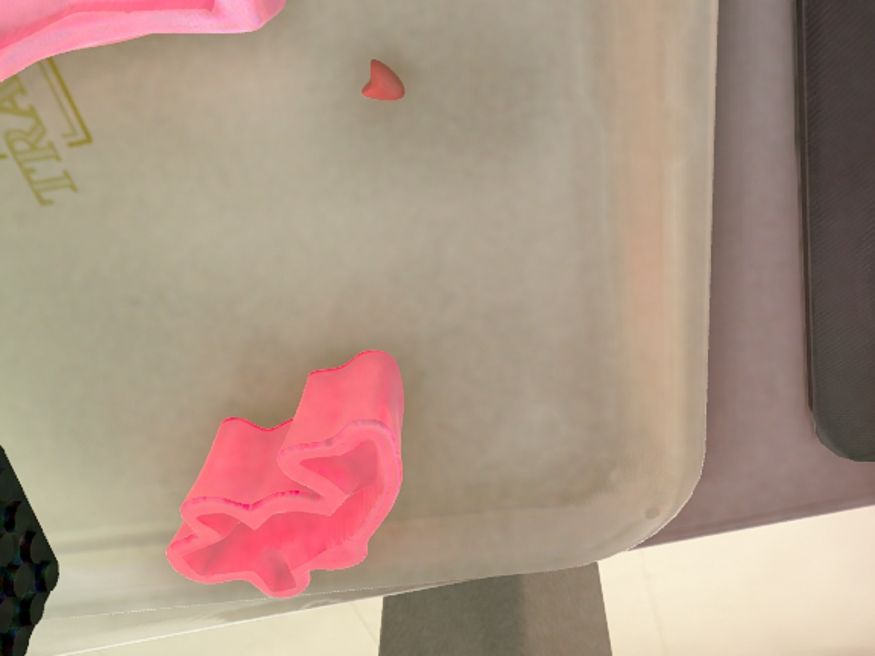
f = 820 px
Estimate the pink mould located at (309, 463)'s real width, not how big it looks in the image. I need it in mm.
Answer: 50 mm
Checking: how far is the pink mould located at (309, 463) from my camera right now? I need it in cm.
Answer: 19.1 cm
